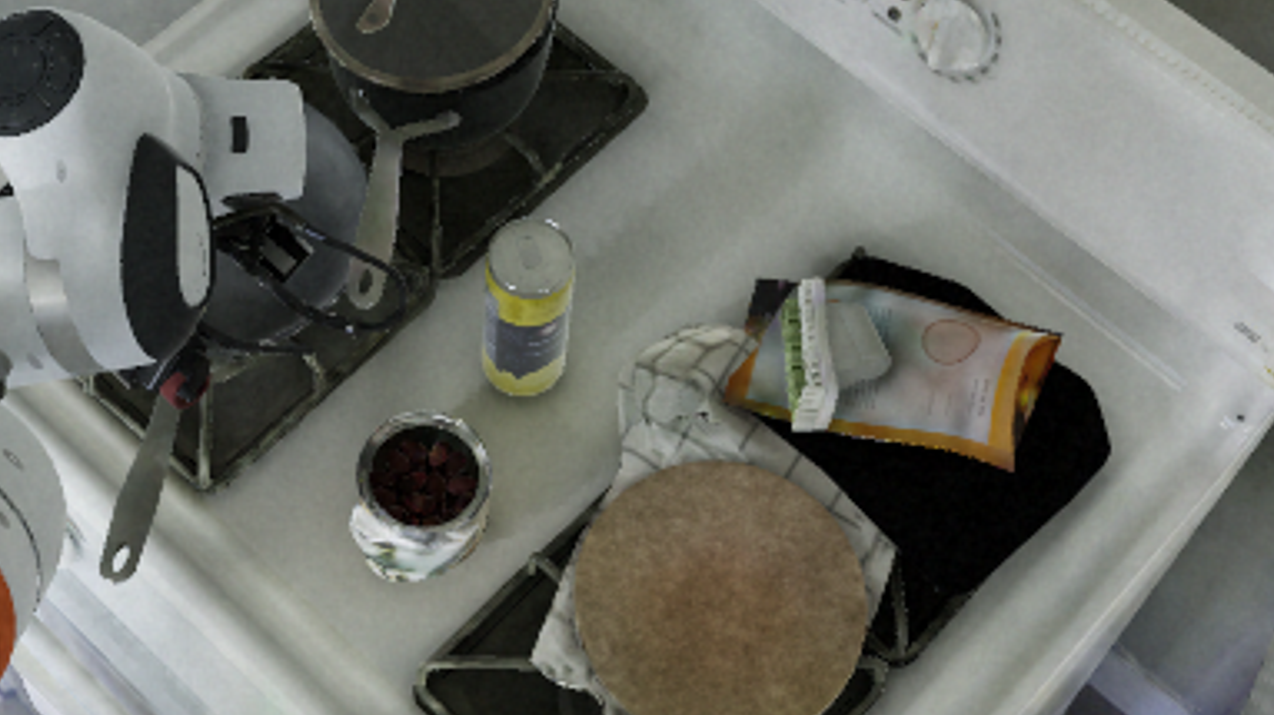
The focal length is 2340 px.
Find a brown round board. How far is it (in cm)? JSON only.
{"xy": [753, 580], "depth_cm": 144.3}
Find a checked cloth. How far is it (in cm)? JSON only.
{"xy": [660, 394], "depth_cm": 149.8}
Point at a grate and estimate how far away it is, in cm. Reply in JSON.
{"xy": [424, 670], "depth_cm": 142.2}
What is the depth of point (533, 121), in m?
1.69
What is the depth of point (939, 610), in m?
1.50
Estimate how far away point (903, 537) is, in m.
1.47
